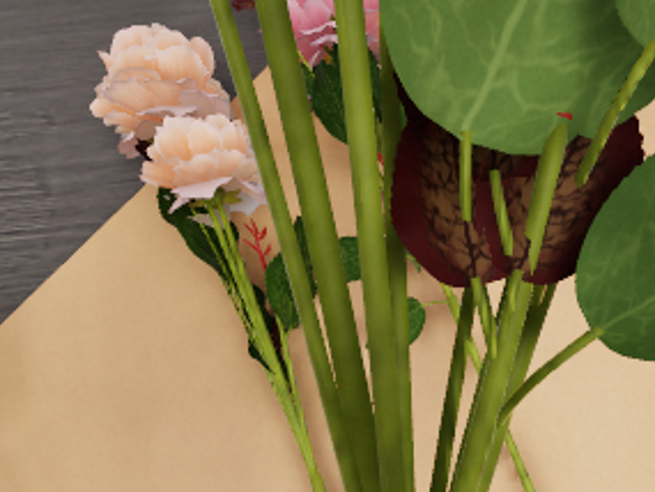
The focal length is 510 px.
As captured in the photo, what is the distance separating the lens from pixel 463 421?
24.0 centimetres

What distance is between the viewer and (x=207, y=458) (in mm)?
253

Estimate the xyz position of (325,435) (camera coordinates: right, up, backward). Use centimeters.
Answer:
(0.2, -9.4, -24.8)

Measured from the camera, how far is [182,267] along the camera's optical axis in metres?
0.291

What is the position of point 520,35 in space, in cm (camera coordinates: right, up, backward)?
(1.8, 1.9, -4.5)

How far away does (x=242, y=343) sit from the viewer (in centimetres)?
27.1

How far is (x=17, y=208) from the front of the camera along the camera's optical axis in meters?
0.320

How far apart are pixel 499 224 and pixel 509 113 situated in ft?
0.035

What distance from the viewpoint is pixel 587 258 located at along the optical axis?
0.149 ft

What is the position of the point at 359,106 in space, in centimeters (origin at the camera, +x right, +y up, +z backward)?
(0.4, 1.3, -5.1)

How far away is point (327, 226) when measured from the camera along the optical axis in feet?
0.192

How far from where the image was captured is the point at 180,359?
27.3 centimetres

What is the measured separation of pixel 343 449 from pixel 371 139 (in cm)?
3.5

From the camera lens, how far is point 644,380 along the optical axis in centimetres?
23.2
